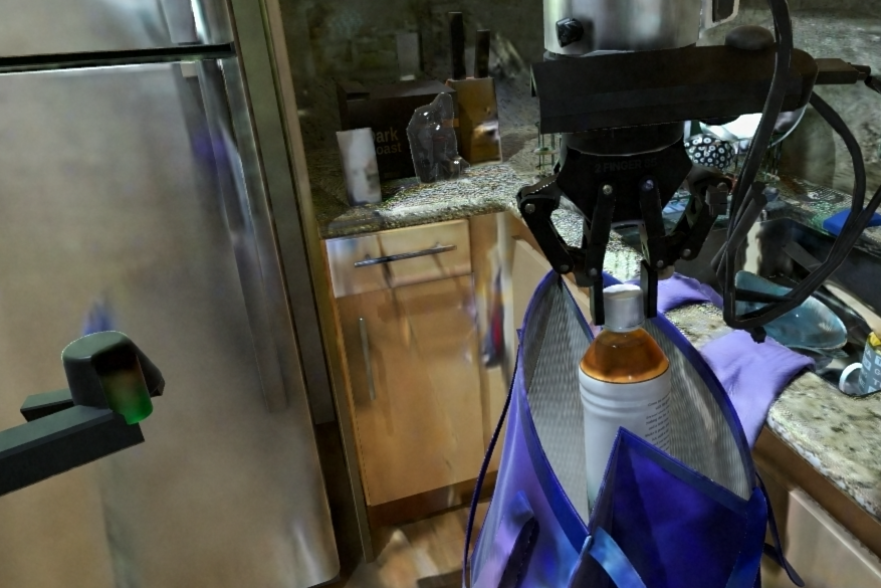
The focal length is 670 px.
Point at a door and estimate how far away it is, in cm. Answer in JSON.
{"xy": [432, 345], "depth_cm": 149.2}
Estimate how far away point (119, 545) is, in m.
1.277
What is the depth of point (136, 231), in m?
1.057
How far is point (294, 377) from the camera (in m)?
1.275
